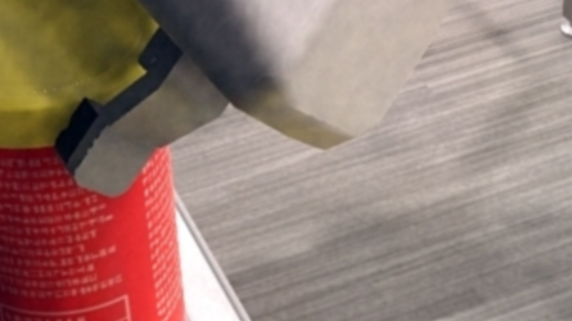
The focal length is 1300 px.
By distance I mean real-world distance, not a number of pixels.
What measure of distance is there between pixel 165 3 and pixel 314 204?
118.7cm

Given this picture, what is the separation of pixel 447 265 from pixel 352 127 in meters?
1.125

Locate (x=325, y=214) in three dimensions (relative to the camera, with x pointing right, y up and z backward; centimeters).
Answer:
(4.4, -6.1, -146.9)

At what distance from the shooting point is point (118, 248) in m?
0.366

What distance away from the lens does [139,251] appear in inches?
14.71

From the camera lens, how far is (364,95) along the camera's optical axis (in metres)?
0.285

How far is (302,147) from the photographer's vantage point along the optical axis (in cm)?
156.7

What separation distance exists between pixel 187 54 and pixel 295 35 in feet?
0.114

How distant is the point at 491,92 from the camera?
1.635m

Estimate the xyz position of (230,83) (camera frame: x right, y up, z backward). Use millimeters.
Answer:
(-12, 17, -279)

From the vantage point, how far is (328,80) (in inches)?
10.91

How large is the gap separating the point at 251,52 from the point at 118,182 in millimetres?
70

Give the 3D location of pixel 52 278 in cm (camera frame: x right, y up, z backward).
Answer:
(-6.5, -3.3, -36.5)

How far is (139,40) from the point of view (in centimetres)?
34.8

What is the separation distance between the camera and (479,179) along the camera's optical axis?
1.504m

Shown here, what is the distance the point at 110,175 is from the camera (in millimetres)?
328
